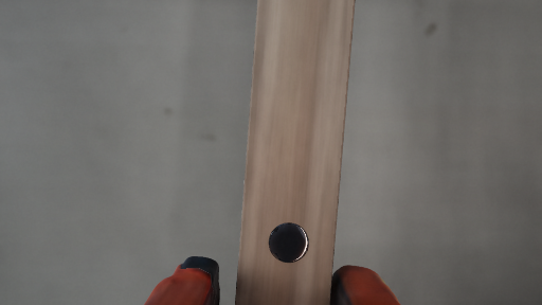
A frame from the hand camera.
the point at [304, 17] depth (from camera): 11.1 cm
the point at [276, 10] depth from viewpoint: 11.1 cm
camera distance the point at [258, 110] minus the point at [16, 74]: -5.7 cm
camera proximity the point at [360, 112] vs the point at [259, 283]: the point at [259, 283]
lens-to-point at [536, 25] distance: 17.2 cm
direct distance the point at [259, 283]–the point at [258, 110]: 3.2 cm
